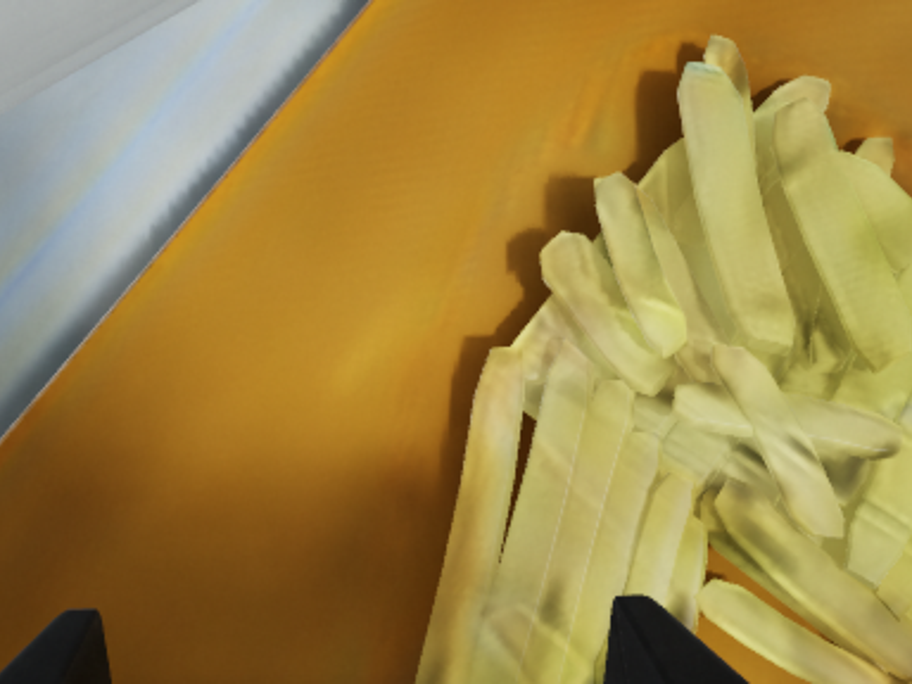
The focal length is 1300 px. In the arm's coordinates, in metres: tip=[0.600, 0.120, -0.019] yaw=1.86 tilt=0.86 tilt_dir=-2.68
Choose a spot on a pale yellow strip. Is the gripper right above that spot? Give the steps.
Pale yellow strip: at (908, 490)
Spot straight below the gripper: (432, 680)
Offset right in the picture ~ 0.054 m
Offset up in the picture ~ 0.017 m
Picture right, in the arm's axes = (cos(yaw), sin(yaw)) = (cos(1.86), sin(1.86)) = (-0.285, 0.958)
Picture up, in the arm's axes = (-sin(yaw), cos(yaw)) = (-0.958, -0.285)
Move = offset right * picture right + offset up * picture up = 0.054 * (-0.285, 0.958) + 0.017 * (-0.958, -0.285) = (-0.032, 0.047) m
Goal = tip + move = (0.600, 0.120) + (-0.032, 0.047) = (0.568, 0.167) m
Distance to move = sqrt((-0.032)**2 + 0.047**2) = 0.057 m
Lined up (within 0.02 m)? 0.057 >= 0.02, so no
